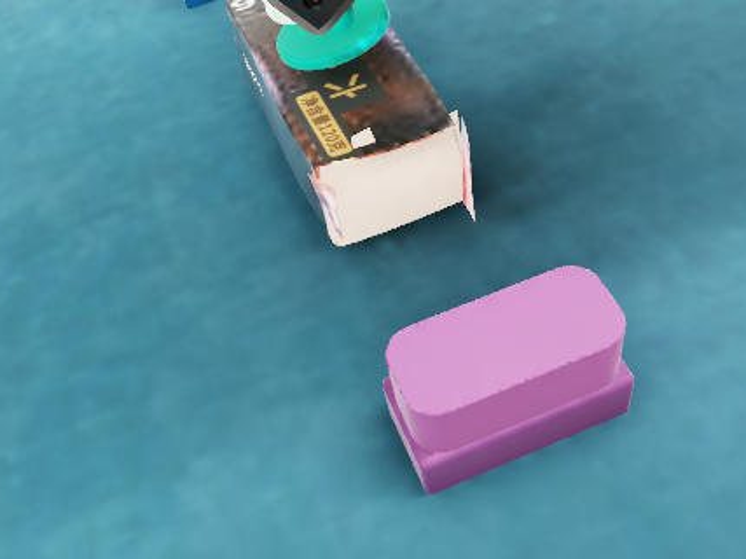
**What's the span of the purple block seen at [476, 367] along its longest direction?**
Measured end to end, the purple block seen at [476, 367] is approximately 69 mm.

